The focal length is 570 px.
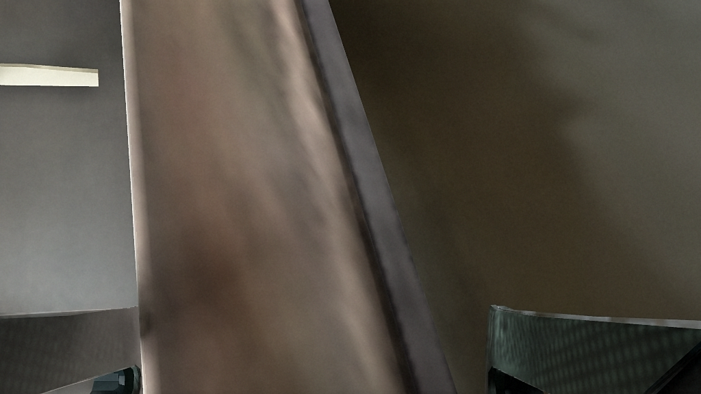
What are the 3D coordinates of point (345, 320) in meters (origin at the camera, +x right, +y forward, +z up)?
(-0.001, 0.082, -0.018)

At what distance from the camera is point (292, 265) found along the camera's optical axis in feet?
0.278

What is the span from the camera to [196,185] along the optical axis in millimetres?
88

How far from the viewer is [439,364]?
0.277 feet

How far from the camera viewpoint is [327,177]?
95 mm

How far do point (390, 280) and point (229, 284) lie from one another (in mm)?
25

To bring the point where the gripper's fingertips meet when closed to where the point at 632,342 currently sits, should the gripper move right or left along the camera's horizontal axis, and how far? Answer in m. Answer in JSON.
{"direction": "right", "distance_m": 0.030}

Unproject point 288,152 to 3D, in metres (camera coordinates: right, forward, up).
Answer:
(-0.010, 0.096, 0.008)

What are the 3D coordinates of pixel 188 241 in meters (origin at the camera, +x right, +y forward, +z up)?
(-0.023, 0.083, -0.007)

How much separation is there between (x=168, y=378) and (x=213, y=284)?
14mm

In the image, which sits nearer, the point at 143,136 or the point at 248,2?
the point at 143,136

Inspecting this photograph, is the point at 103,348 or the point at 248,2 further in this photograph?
the point at 248,2

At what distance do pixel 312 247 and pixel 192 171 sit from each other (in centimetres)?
2.2

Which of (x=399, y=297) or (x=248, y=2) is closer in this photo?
(x=399, y=297)

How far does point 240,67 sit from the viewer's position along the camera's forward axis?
10.4 cm

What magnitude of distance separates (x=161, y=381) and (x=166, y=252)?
0.018 meters

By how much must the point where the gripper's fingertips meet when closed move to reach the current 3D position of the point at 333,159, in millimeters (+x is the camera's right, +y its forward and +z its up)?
(3, 0, 32)

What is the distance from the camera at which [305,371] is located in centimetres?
7.7

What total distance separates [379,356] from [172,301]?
30 mm

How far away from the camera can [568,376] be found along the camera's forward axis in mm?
60

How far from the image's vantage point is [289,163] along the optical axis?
0.095 metres

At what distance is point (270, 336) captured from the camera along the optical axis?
78mm

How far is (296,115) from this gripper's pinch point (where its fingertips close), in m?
0.040
